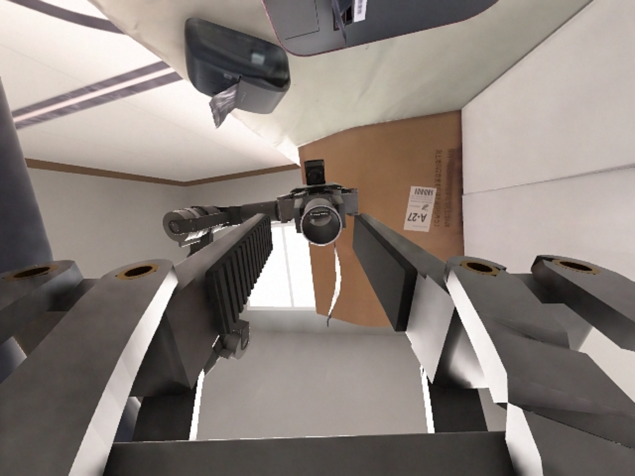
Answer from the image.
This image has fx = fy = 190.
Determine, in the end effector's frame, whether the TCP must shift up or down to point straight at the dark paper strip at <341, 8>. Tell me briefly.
The gripper should go up.
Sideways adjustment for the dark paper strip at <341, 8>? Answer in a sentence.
The lateral shift required before the jaws line up with the dark paper strip at <341, 8> is 1.9 centimetres right.
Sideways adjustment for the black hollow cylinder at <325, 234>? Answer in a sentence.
The lateral shift required before the jaws line up with the black hollow cylinder at <325, 234> is 1.0 centimetres right.
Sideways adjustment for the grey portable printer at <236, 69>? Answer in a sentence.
The lateral shift required before the jaws line up with the grey portable printer at <236, 69> is 9.4 centimetres left.
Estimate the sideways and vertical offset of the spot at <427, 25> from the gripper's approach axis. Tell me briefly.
Move the gripper 8.7 centimetres right and 13.6 centimetres up.
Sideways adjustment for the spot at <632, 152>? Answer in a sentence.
The lateral shift required before the jaws line up with the spot at <632, 152> is 38.8 centimetres right.
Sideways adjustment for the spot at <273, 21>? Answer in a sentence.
The lateral shift required before the jaws line up with the spot at <273, 21> is 2.6 centimetres left.
